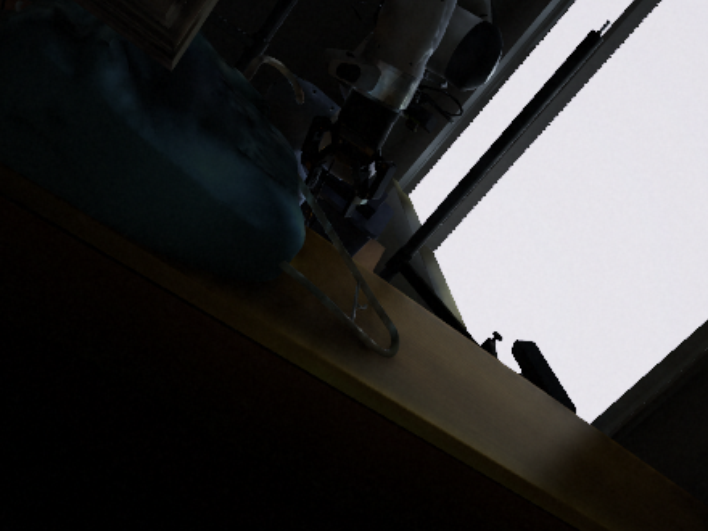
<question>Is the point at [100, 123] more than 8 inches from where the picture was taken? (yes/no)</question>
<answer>yes</answer>
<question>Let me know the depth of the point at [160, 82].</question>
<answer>~19.0 inches</answer>
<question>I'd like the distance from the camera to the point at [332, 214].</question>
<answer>~67.0 inches</answer>
